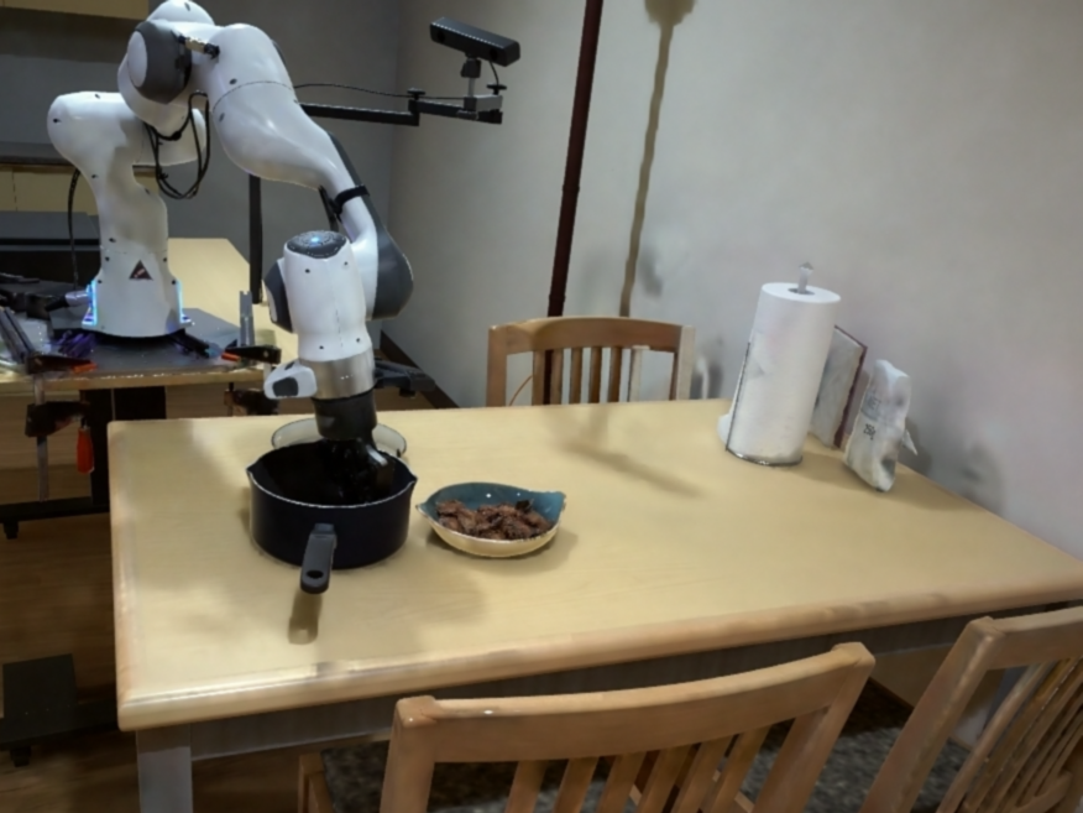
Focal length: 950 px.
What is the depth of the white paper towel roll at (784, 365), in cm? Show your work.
Physical size ≈ 28.2 cm
Edge pixels: (762, 461), (801, 294)
Size in pixels = √((801 − 762)² + (461 − 294)²) = 171 px
Distance = focal length × physical size ÷ size in pixels = 950 × 28.2 ÷ 171 = 156.7 cm
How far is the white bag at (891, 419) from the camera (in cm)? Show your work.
Physical size ≈ 18.3 cm
Edge pixels: (870, 483), (907, 375)
Size in pixels = √((907 − 870)² + (483 − 375)²) = 114 px
Distance = focal length × physical size ÷ size in pixels = 950 × 18.3 ÷ 114 = 152.5 cm
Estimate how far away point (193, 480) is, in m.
1.359
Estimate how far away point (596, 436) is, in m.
1.663
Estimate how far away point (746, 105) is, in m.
2.024
